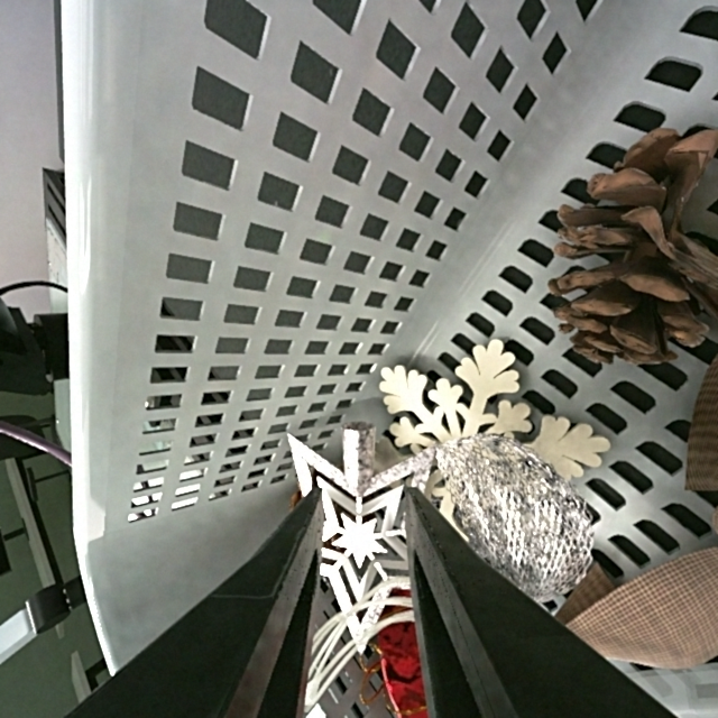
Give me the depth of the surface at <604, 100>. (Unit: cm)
Around 9 cm.
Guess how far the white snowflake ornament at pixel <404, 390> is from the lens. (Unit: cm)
Around 13 cm.
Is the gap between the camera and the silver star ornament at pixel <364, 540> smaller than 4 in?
Nope.
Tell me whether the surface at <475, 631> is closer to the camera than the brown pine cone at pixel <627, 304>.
Yep.
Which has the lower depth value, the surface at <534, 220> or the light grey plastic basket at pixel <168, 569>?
The surface at <534, 220>.
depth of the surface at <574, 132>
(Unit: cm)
Around 9 cm.
